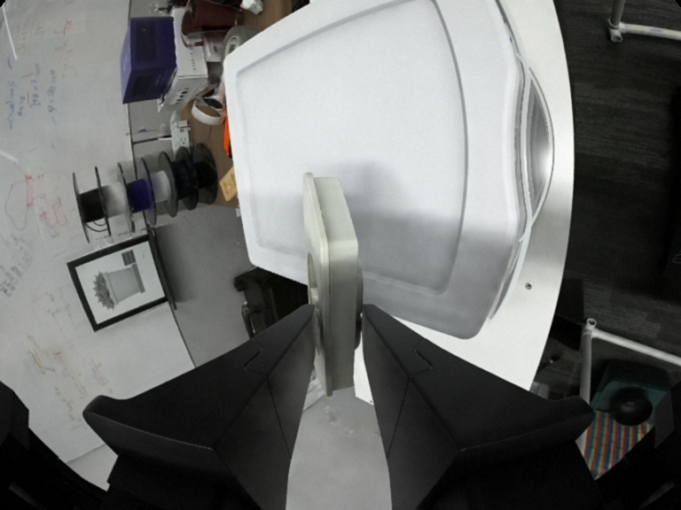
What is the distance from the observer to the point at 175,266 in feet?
3.241

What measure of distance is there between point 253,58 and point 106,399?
0.666ft

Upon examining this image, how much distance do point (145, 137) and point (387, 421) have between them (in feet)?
3.620

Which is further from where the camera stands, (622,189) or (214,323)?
(214,323)

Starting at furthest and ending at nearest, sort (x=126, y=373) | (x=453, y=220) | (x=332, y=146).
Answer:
(x=126, y=373), (x=332, y=146), (x=453, y=220)

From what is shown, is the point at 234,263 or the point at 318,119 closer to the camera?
the point at 318,119

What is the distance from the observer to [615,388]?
0.610m

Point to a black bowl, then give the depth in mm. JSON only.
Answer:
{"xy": [631, 407], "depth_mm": 549}

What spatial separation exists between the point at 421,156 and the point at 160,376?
4.258 feet

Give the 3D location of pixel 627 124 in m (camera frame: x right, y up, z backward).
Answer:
(0.897, 0.409, -0.519)

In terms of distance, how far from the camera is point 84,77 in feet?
1.820

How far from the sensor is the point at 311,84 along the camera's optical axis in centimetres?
14.0

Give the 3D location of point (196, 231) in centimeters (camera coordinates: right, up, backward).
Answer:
(-56.0, 9.1, -103.2)

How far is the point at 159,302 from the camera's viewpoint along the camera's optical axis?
0.924 metres

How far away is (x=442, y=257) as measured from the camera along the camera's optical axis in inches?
4.92

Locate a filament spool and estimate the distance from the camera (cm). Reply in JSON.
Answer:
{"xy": [119, 201], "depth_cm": 59.5}

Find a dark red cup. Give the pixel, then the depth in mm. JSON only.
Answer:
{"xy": [197, 16], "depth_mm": 400}

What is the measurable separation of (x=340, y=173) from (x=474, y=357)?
0.295m

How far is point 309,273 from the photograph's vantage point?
11.1cm

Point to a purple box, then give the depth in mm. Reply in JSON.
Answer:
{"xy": [142, 70], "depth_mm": 423}

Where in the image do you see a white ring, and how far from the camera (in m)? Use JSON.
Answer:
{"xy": [217, 96], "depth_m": 0.582}

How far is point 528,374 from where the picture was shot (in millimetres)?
274
